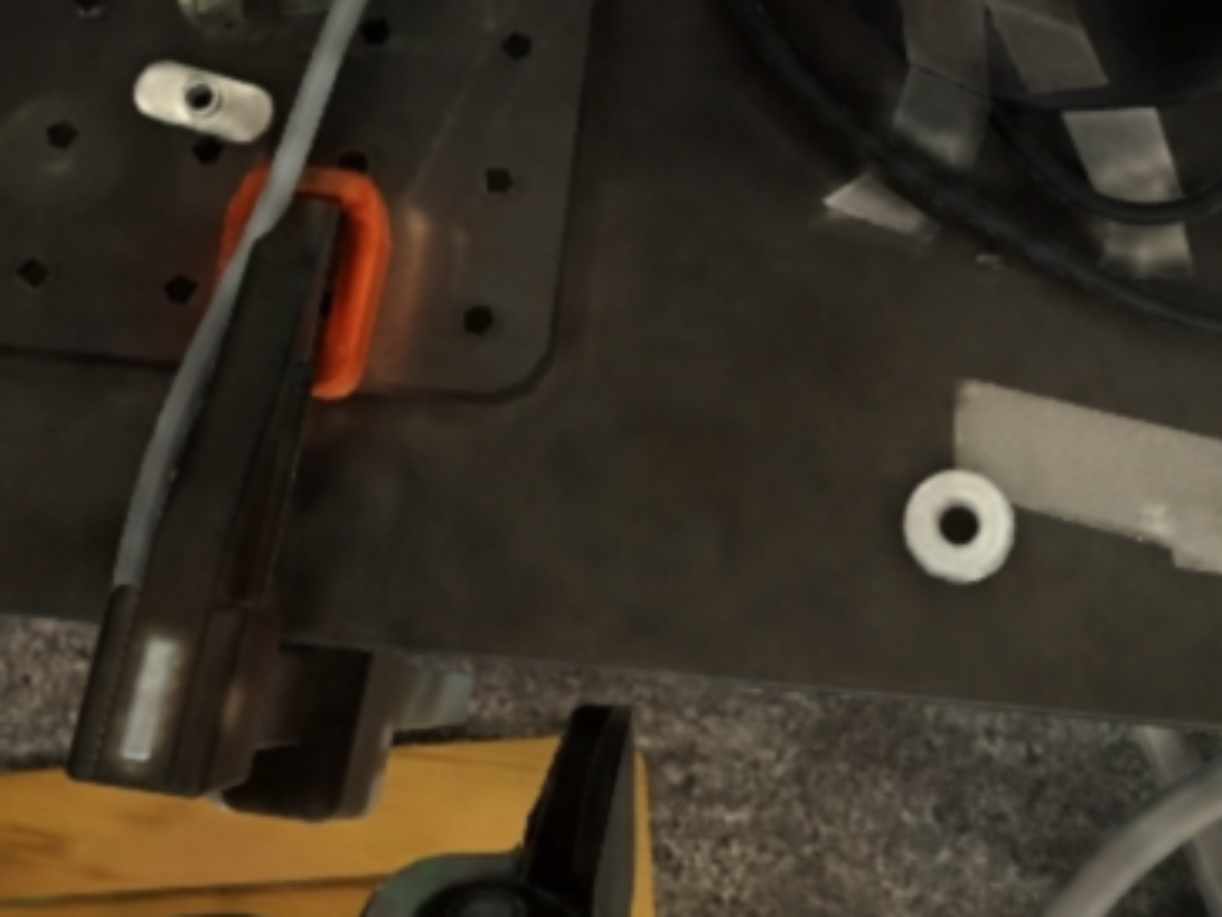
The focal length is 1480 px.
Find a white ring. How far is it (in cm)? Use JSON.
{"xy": [988, 508], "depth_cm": 25.8}
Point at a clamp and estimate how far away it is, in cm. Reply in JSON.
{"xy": [229, 733], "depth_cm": 21.2}
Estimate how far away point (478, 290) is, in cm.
25.4
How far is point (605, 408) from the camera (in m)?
0.26
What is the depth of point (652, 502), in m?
0.26
